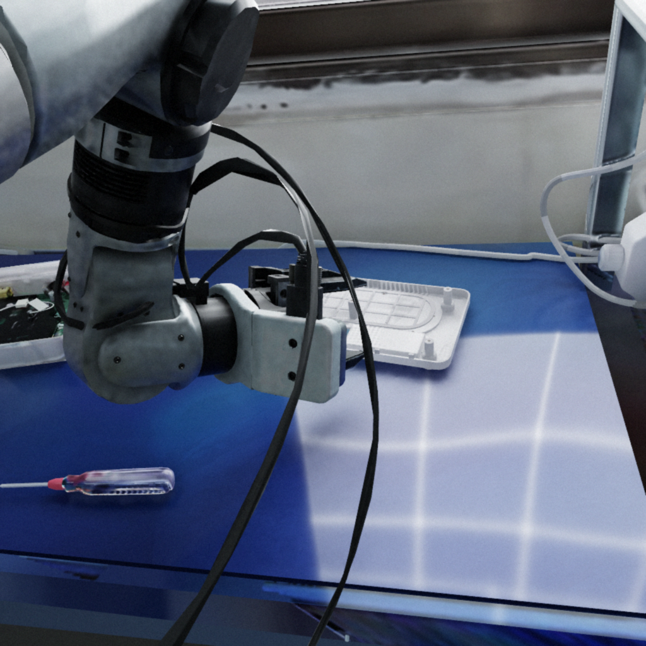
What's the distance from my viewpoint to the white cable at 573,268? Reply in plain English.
The depth of the white cable at 573,268 is 589mm.
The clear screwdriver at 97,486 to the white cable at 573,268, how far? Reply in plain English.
The actual distance between the clear screwdriver at 97,486 and the white cable at 573,268 is close to 435mm.
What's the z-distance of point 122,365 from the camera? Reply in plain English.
The camera is separated from point 122,365 by 360mm.
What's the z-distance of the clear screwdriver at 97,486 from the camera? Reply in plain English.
The clear screwdriver at 97,486 sits 445mm from the camera.
